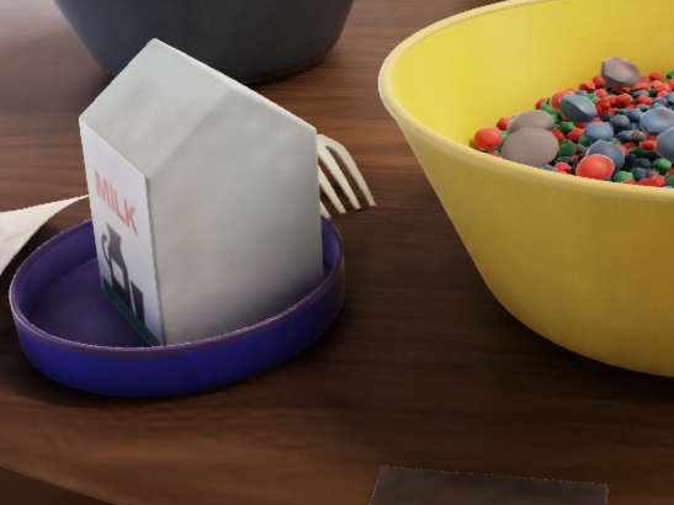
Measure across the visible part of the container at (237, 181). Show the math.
Physical size ≈ 6.7 cm
Edges: (89, 201), (317, 171)
Apparent size = √((317 − 89)² + (201 − 171)²) = 230 px
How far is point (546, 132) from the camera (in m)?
0.304
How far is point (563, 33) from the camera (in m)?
0.372
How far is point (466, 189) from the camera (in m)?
0.256
